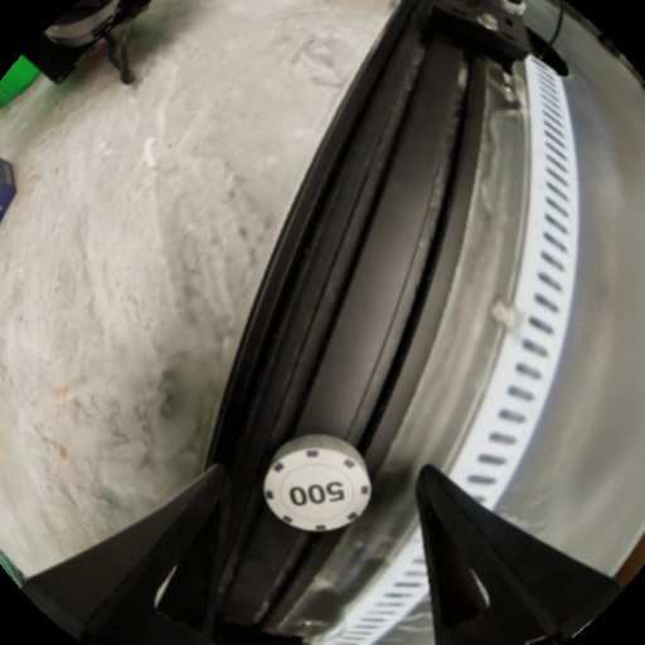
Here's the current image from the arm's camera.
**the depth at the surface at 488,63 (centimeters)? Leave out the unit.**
10.1

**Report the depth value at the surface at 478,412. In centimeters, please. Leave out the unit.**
10.0

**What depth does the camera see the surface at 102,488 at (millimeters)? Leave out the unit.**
105

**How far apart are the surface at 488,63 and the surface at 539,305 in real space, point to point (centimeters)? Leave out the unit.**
16.3

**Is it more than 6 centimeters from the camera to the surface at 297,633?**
Yes

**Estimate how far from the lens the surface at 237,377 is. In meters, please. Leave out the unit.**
0.121

